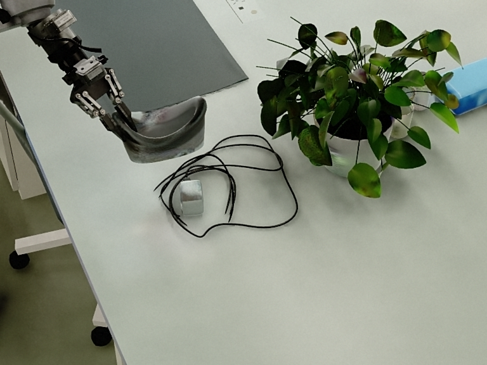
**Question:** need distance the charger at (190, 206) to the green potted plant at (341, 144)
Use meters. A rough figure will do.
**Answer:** ~0.3 metres

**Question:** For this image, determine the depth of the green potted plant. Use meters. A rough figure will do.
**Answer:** ~2.3 metres

